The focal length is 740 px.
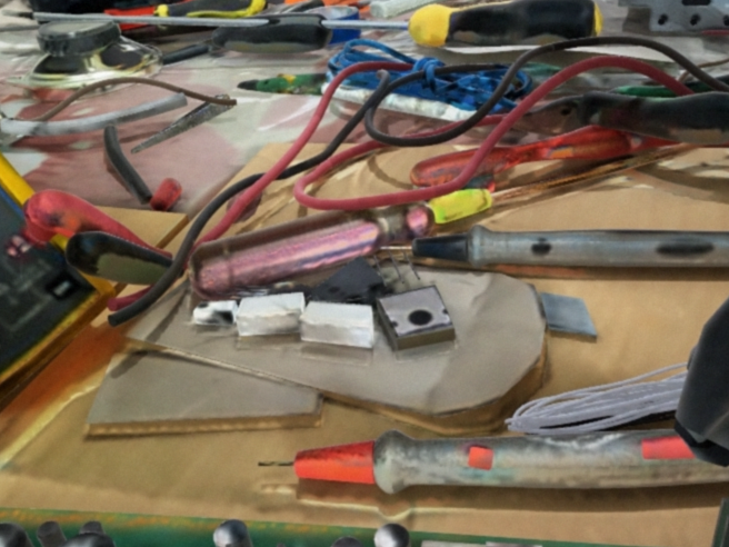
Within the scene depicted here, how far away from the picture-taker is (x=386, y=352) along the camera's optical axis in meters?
0.240

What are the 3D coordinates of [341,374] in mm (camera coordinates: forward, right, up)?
(233, -7, -32)

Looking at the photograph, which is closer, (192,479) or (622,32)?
(192,479)

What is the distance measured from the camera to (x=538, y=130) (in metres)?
0.368

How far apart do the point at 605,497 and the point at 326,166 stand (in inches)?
8.42

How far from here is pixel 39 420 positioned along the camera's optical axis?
9.21 inches

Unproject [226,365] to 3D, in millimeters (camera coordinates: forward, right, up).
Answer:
(244, -46, -30)

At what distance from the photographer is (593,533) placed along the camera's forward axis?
0.178 metres

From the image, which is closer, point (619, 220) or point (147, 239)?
point (619, 220)

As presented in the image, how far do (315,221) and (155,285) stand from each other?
6.4 cm

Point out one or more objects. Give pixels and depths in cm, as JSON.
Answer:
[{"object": "grey wire coil", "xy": [582, 417], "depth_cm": 20.6}, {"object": "grey red test probe", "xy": [641, 457], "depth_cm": 18.2}, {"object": "black yellow screwdriver", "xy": [551, 22], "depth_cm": 46.0}, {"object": "white resistor", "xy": [249, 324], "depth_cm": 25.0}]

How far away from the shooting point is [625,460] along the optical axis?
183 millimetres

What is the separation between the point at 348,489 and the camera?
0.648ft

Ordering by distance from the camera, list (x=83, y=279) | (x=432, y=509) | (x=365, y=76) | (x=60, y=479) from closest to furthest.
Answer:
(x=432, y=509), (x=60, y=479), (x=83, y=279), (x=365, y=76)

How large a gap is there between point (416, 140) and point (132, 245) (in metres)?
0.138

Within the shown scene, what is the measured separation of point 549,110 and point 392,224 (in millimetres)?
122

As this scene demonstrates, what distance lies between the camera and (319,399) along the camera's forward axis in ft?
0.738

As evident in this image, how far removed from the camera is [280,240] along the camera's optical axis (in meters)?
0.275
